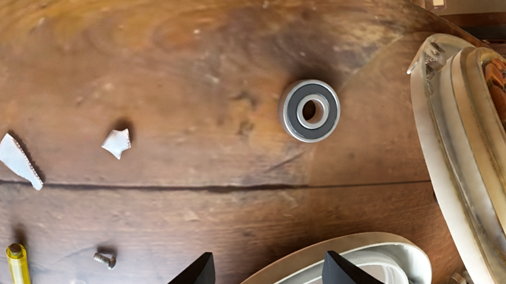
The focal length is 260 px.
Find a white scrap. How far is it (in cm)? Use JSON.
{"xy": [10, 157], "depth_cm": 9.7}
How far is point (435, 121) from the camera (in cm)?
8.8
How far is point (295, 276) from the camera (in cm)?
13.6
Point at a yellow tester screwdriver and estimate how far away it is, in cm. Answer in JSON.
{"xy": [23, 277], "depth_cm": 10.7}
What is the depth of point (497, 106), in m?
0.081
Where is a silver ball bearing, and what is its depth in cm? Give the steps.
Pixel: (321, 97)
Endpoints: (280, 95), (337, 123)
Apparent span = sqrt((337 - 280)^2 + (123 - 95)^2) = 64 px
Real span ≈ 3.3 cm
Depth = focal length * real span / apparent span = 260 * 3.3 / 64 = 13.4 cm
